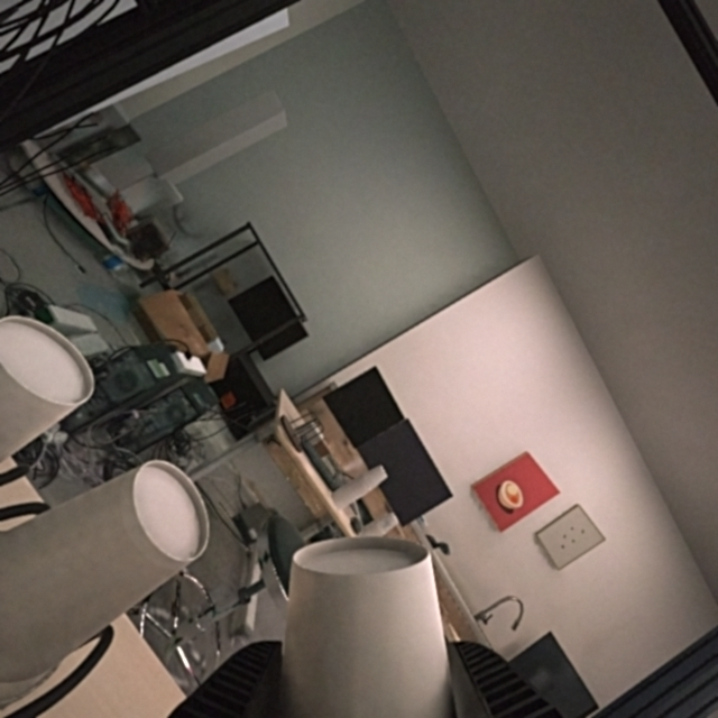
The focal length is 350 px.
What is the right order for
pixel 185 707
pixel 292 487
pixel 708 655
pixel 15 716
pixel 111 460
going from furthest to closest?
pixel 292 487 → pixel 111 460 → pixel 708 655 → pixel 15 716 → pixel 185 707

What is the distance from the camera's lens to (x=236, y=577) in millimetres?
1669

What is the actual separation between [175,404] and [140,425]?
15.8 cm

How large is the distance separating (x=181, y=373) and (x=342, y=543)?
4.938ft

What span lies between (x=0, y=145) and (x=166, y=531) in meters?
1.15

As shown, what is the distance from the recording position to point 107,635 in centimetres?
18.6

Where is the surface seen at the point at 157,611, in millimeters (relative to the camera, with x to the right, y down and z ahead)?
(-671, 843, 1155)

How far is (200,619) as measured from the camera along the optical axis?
3.389 feet

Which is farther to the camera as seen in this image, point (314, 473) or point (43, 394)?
point (314, 473)

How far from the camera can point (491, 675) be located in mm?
115

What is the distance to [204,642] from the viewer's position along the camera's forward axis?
1.27 meters

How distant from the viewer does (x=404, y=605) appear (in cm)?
11.2

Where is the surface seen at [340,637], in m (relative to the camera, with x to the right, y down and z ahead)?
(-0.006, 0.086, 0.107)

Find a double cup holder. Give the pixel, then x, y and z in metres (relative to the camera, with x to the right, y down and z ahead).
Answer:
[108, 631], at (-0.137, 0.148, 0.189)

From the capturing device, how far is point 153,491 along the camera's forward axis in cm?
17.1

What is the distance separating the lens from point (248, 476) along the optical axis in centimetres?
166.5

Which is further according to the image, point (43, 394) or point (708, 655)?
point (708, 655)

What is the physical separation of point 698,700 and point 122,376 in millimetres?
1896
